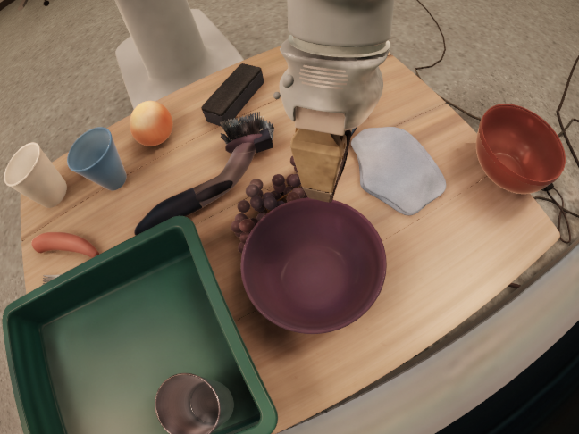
Input: What depth does the camera see the red bowl at pixel [524, 150] at in cm? Leave out the unit.
Output: 45.5
Input: Camera-to-white cup at pixel [26, 179] range in cm? Leave out the unit.
Output: 43.4
Input: Is it the case that the blue cup at pixel [96, 166] lies farther from the camera than the orange fruit at pixel [159, 126]? (Y/N)
Output: N
Input: How far is the purple bowl at pixel [307, 287] to the orange fruit at pixel [159, 126] in cm? Leave out the unit.
Output: 34.4
Input: Hey, which is nearer the camera, the spot at pixel [165, 63] or the purple bowl at pixel [307, 287]?
Output: purple bowl at pixel [307, 287]
Input: Work out how far the spot at pixel [35, 260] is from the camera's viewpoint. (Unit: cm) Leave out the unit.
Output: 48.0
Input: Of the spot at pixel [272, 248] and the spot at pixel [133, 12], which lies nearer to the camera?
Output: spot at pixel [272, 248]
